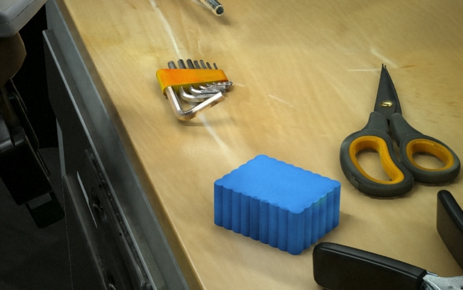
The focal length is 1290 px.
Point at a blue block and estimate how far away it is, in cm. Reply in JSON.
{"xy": [275, 194], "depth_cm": 75.7}
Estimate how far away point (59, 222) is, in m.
2.472
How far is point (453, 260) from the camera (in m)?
0.745
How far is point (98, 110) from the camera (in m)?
0.994
